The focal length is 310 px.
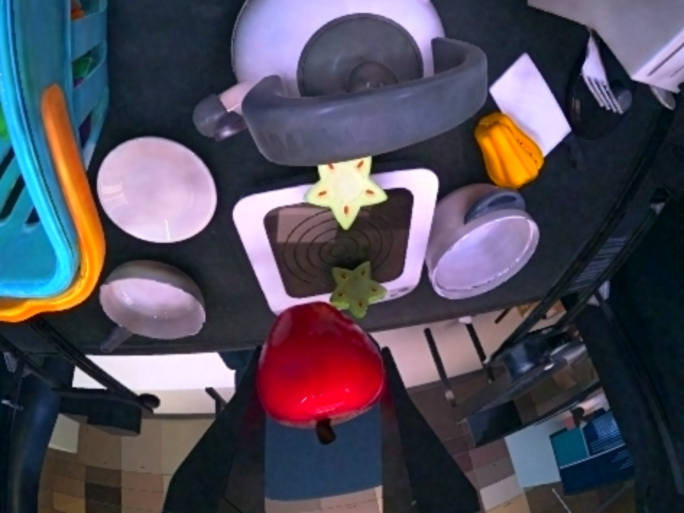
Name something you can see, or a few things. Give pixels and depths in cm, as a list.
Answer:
- toy fork (592, 70): 12.1 cm
- toy bell pepper (515, 158): 20.5 cm
- toy kettle (259, 29): 10.9 cm
- toy frying pan (178, 299): 31.1 cm
- red apple (310, 383): 10.2 cm
- toy pot (488, 253): 32.7 cm

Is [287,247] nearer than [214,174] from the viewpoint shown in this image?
No

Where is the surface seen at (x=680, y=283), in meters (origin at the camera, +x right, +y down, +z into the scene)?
(0.652, 0.047, 0.345)

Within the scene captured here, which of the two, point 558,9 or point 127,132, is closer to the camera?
point 558,9

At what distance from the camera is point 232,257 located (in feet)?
0.94

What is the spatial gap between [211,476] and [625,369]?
0.83 meters

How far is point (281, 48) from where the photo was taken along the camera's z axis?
11.0cm

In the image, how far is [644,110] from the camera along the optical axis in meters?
0.22

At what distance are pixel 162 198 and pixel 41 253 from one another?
12.2 cm

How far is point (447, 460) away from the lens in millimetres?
86

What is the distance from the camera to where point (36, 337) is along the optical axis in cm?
31.9

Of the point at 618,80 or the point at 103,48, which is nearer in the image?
the point at 103,48

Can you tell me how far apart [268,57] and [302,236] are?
142 millimetres

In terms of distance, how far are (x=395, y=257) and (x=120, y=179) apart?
241 millimetres

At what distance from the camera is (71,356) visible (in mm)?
340

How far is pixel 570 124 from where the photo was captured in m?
0.23

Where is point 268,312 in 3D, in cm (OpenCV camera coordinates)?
(-8.9, 6.8, 36.6)

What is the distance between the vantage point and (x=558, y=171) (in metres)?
0.28
